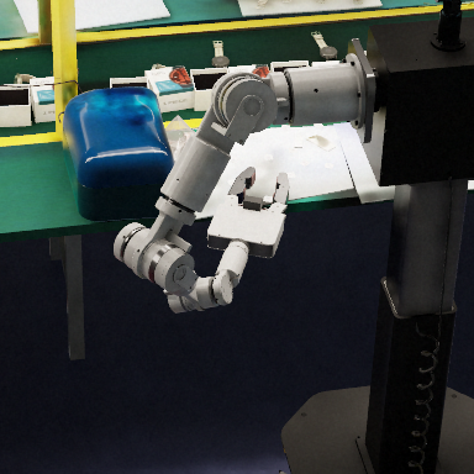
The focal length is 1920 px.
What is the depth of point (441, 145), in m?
3.85
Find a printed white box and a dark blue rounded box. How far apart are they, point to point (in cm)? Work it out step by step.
Printed white box: pixel (174, 82), depth ≈ 477.9 cm
Dark blue rounded box: pixel (122, 159), depth ≈ 434.3 cm
Gap in the image plane ≈ 23.1 cm
Depth gap = 477.9 - 434.3 = 43.6 cm
Straight-line distance = sqrt(gap in the image plane^2 + depth gap^2) = sqrt(23.1^2 + 43.6^2) = 49.3 cm
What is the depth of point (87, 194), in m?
4.38
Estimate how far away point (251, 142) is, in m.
4.69
